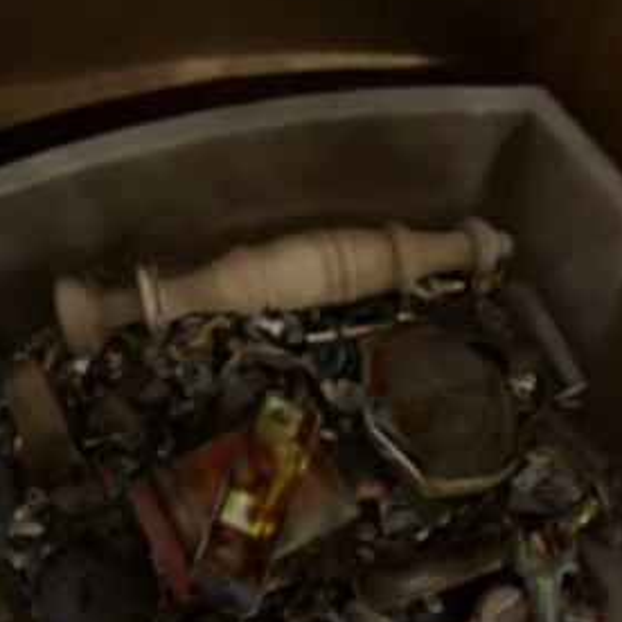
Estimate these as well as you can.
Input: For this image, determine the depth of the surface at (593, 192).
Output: It's roughly 17.6 cm from the lens.
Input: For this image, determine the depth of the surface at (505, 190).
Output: It's roughly 23.0 cm from the lens.
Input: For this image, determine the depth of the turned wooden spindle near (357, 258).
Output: It's roughly 18.9 cm from the lens.
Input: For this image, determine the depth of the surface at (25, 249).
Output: It's roughly 17.6 cm from the lens.
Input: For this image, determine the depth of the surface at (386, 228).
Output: It's roughly 19.9 cm from the lens.
